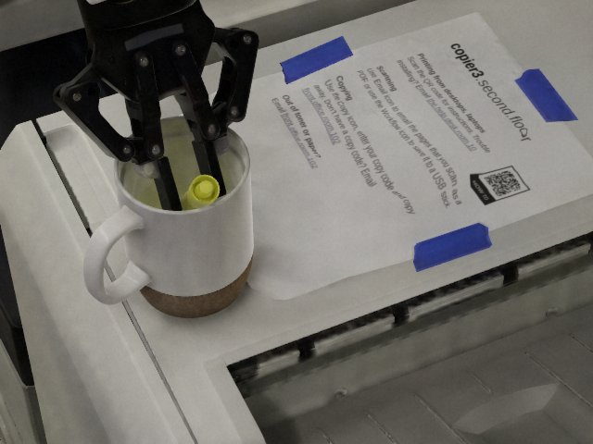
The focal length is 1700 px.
> In this picture, how far from the camera is the white paper at (467, 173)?
1.24m
> camera to the white mug at (218, 248) distance pls
1.10m
> Is the spot at pixel (408, 196) or is the spot at pixel (120, 11) the farther one from the camera?
the spot at pixel (408, 196)
> Camera-to-spot at pixel (447, 348) range?
1.25m
> Distance, the spot at pixel (344, 113) to the spot at pixel (120, 11)?
0.30m
> How much distance separates the camera from the spot at pixel (164, 183)?
1.08m
> What's the as-the-crow-flies distance from the spot at pixel (360, 117) to the spot at pixel (447, 348)?
0.19m
> Need depth of the spot at pixel (344, 113) from the camera.
1.29m
